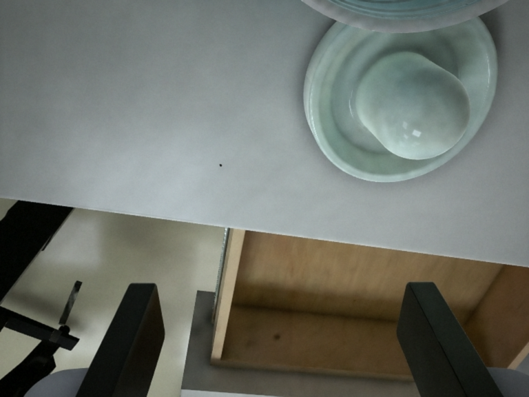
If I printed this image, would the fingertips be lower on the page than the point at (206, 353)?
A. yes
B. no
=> B
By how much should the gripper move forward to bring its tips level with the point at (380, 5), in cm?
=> 2.4 centimetres
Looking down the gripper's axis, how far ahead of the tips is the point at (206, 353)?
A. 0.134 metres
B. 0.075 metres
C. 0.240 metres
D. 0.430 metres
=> C
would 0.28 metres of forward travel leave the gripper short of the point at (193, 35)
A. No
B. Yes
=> A
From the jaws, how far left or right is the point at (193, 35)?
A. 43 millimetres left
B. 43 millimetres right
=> A
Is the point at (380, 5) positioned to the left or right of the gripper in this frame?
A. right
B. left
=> A
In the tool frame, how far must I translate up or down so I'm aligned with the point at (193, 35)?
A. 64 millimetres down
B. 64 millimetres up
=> B
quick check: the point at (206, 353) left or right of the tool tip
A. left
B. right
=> A
